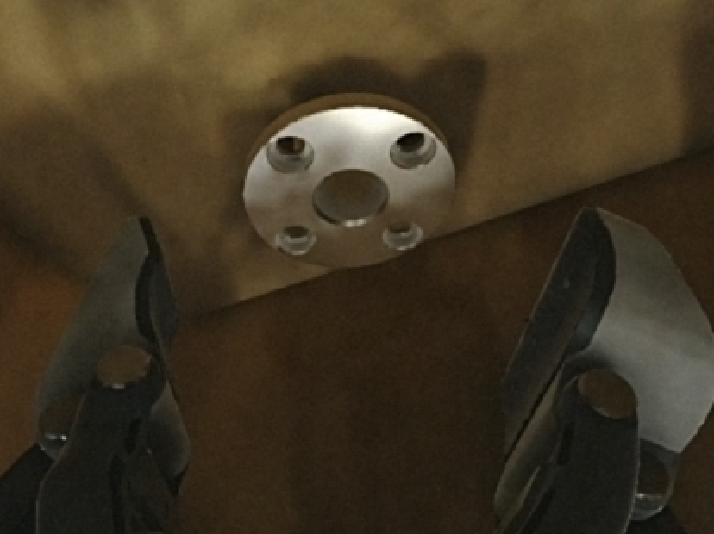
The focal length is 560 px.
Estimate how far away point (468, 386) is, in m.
0.158
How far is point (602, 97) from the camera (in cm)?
15.9
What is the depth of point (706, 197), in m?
0.165
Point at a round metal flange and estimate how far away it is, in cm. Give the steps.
Location: (338, 205)
Endpoints: (243, 180), (457, 180)
Span in pixels = 457 - 243 = 214 px
Physical span ≈ 5.4 cm
Depth = focal length · physical span / span in pixels = 560 · 5.4 / 214 = 14.1 cm
